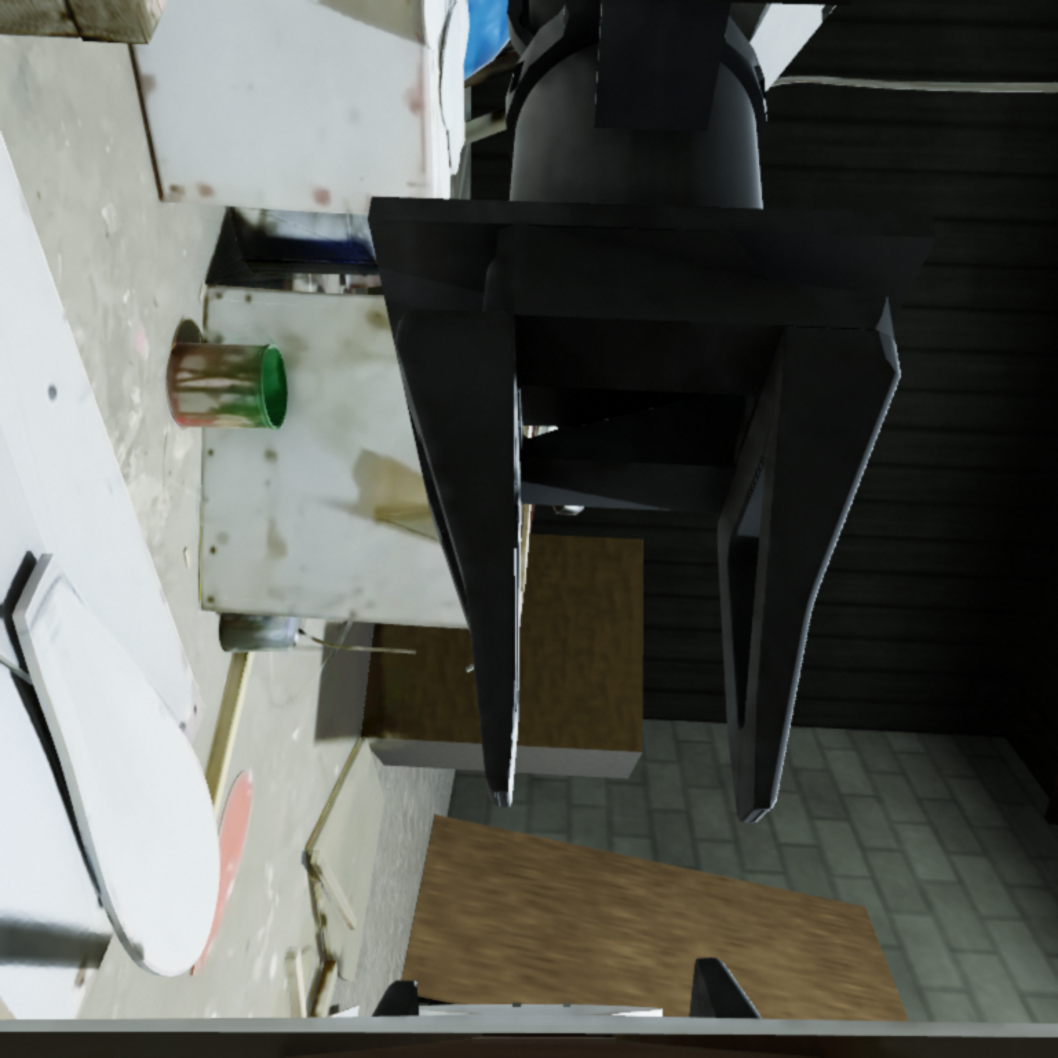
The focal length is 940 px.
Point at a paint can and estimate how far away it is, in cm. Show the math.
Pixel: (259, 369)
Edge pixels: (165, 385), (287, 387)
Apparent size = √((287 − 165)² + (387 − 385)²) = 122 px
Real size ≈ 14.7 cm
Distance from the camera = focal length × real size ÷ apparent size = 940 × 14.7 ÷ 122 = 113.3 cm
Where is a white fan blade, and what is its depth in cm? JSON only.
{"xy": [164, 803], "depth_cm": 31.4}
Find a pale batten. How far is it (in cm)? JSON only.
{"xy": [226, 750], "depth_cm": 129.5}
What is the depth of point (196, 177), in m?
1.03
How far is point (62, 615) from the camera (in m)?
0.24
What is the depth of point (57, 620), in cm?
23.5
